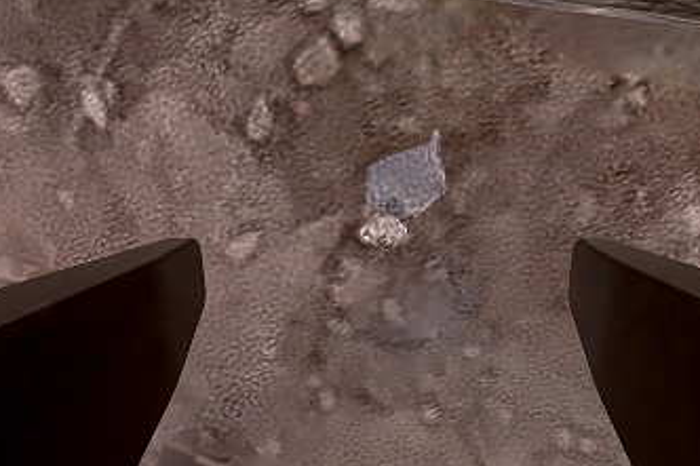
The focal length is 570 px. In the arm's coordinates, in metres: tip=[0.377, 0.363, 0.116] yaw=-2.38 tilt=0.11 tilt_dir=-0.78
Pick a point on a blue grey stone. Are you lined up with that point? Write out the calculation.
Blue grey stone: pixel (395, 192)
Going straight down, the gripper lands at: (390, 189)
Offset right in the image ~ 0.001 m
Offset up in the image ~ -0.001 m
Image right, in the arm's axes = (cos(yaw), sin(yaw)) = (cos(-2.38), sin(-2.38)) = (-0.724, -0.690)
Image up, in the arm's axes = (-sin(yaw), cos(yaw)) = (0.690, -0.724)
Move = offset right * image right + offset up * image up = 0.001 * (-0.724, -0.690) + (-0.001) * (0.690, -0.724) = (-0.001, 0.000) m
Target = tip + move = (0.377, 0.363) + (-0.001, 0.000) = (0.376, 0.363) m
Length of the move = sqrt((-0.001)**2 + 0.000**2) = 0.001 m
Lined up (within 0.02 m)? 0.001 < 0.02, so yes
